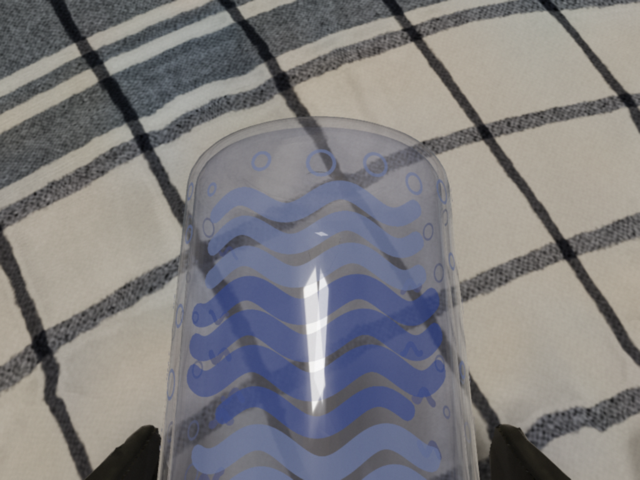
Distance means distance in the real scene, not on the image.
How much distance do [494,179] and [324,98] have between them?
0.075m

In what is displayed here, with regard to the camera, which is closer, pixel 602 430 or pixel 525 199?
pixel 602 430

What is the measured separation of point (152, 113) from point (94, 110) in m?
0.025

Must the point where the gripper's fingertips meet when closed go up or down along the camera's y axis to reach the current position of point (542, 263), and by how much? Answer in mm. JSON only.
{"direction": "up", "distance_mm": 40}

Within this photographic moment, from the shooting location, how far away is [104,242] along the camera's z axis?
143mm

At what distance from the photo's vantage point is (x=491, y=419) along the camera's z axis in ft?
0.414

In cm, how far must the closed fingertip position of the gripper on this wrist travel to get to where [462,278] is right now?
7.6

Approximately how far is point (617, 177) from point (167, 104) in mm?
179

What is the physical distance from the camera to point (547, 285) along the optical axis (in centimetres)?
13.7

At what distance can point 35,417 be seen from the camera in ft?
0.416

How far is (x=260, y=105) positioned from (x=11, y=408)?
13.7cm

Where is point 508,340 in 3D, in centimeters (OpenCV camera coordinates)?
(6.4, 3.4, 13.2)

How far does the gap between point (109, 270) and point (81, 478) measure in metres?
0.067

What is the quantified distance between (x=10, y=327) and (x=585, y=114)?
230mm

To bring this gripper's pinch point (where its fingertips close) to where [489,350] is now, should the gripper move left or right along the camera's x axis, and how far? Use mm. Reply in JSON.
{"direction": "right", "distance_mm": 56}

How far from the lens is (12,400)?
128 millimetres

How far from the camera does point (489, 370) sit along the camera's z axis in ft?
0.427

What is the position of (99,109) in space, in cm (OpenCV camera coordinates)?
(-9.0, -5.4, 15.8)

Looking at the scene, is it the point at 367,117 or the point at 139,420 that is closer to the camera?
the point at 139,420

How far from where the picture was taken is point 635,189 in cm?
14.5

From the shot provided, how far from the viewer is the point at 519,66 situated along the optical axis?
0.529ft

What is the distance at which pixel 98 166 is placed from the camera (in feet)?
0.498

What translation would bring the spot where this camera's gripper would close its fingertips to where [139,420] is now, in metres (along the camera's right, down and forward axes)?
(-0.060, 0.010, 0.033)

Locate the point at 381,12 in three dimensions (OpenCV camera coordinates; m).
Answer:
(0.027, -0.099, 0.168)
